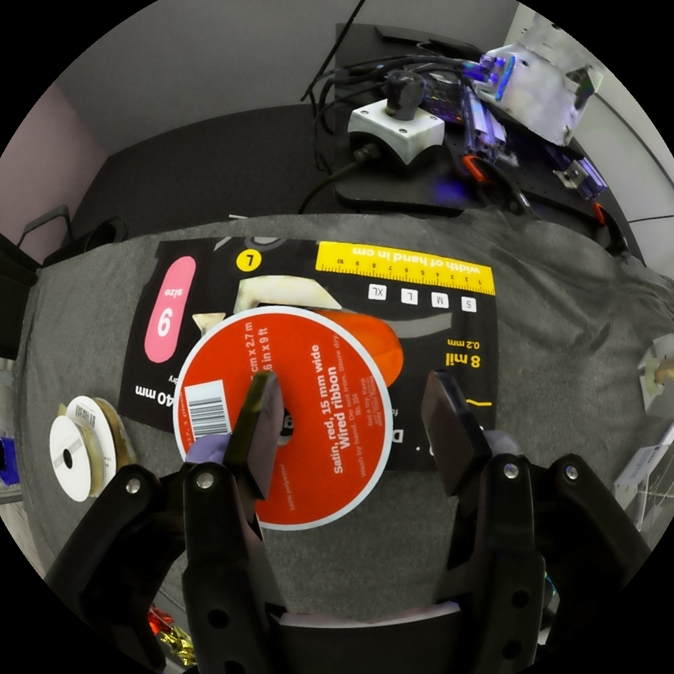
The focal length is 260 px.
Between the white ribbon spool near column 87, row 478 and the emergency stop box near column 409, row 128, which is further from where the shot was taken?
emergency stop box
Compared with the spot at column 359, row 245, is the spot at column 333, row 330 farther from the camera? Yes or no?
No
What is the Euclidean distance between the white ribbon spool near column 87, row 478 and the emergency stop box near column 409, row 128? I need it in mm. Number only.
431
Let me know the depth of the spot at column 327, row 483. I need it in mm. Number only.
96
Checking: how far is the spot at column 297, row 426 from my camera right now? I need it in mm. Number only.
101
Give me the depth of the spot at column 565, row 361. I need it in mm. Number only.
194
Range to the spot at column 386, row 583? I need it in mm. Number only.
150
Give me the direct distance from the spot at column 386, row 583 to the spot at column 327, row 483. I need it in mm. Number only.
163
